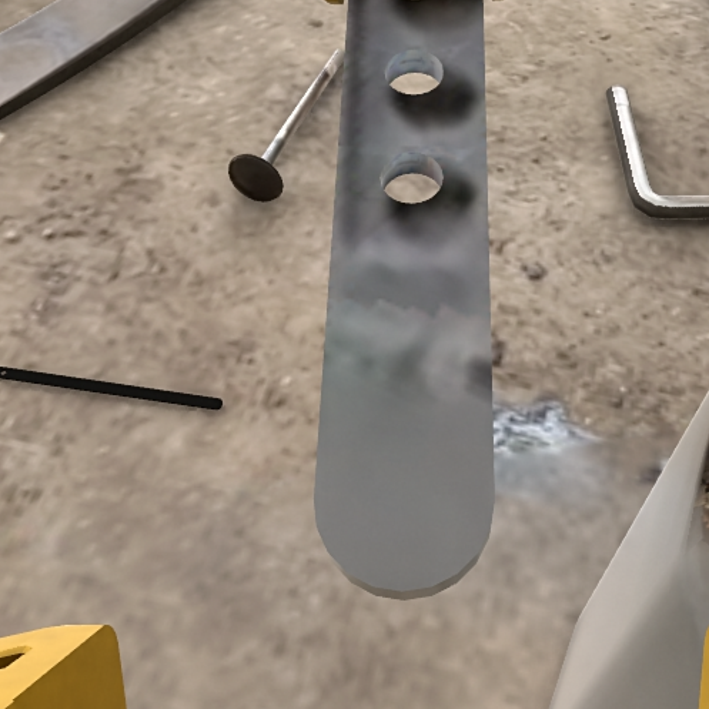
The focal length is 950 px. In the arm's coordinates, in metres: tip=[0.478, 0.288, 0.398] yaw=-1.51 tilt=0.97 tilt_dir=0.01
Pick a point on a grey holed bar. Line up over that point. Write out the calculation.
Grey holed bar: at (381, 440)
Where the gripper would land: below the image
Gap right in the image ≈ -0.004 m
Gap up in the image ≈ 0.036 m
Image right, in the arm's axes = (cos(yaw), sin(yaw)) = (cos(-1.51), sin(-1.51)) = (0.061, -0.998)
Image up, in the arm's axes = (-sin(yaw), cos(yaw)) = (0.998, 0.061)
Move = gap right * image right + gap up * image up = -0.004 * (0.061, -0.998) + 0.036 * (0.998, 0.061) = (0.036, 0.006) m
Target = tip + move = (0.478, 0.288) + (0.036, 0.006) = (0.514, 0.294) m
Distance to move = sqrt(0.036^2 + 0.006^2) = 0.036 m
Lined up before moving (within 0.02 m)? 0.036 >= 0.02, so no
